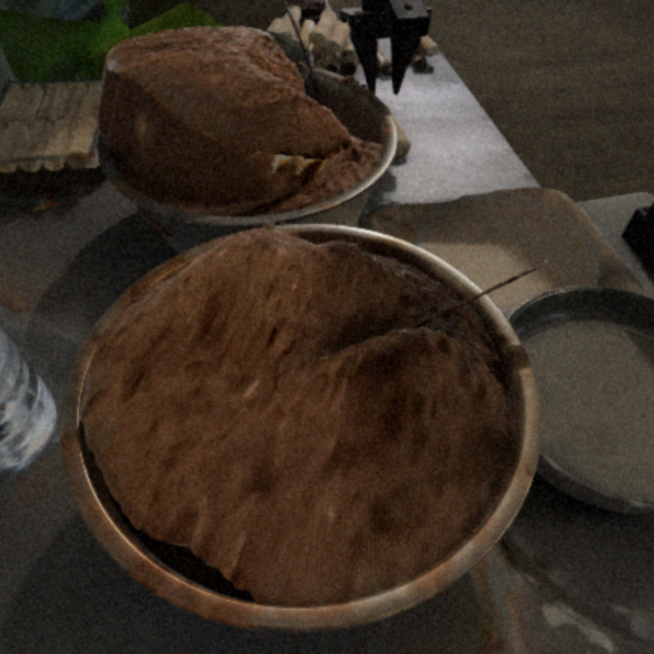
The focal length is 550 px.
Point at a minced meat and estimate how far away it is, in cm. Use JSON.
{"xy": [203, 438], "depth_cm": 31.8}
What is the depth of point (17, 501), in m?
0.43
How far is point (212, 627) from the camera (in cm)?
37.5
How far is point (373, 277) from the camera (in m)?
0.39
